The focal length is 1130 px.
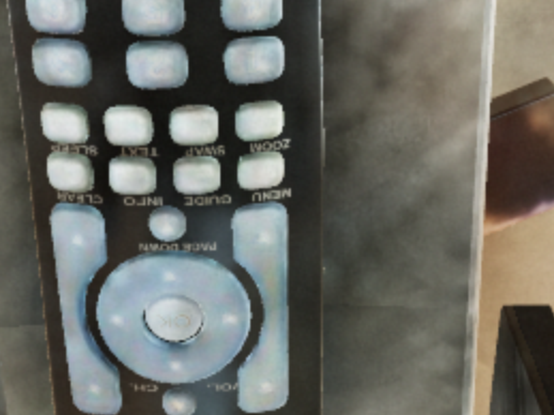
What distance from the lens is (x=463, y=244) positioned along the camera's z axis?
0.212 meters

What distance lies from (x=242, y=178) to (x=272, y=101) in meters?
0.013

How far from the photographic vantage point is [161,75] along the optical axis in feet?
0.551

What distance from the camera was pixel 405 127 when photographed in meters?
0.203

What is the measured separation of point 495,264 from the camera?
835mm

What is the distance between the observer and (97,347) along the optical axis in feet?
0.631

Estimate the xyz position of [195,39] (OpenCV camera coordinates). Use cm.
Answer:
(-1.2, -2.4, 16.7)

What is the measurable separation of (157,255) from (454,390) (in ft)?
0.248

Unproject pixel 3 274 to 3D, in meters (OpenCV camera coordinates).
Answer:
(-0.051, 0.013, 0.209)

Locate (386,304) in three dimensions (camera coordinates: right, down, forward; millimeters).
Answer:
(21, 19, 216)

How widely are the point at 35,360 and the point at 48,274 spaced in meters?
0.034

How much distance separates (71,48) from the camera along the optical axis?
0.167m

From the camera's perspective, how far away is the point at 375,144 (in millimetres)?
203

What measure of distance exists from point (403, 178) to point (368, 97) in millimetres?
17

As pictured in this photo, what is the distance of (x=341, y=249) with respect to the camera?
8.32 inches

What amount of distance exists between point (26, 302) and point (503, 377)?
0.098 m

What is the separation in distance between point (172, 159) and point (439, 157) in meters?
0.054

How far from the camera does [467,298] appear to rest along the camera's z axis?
217mm
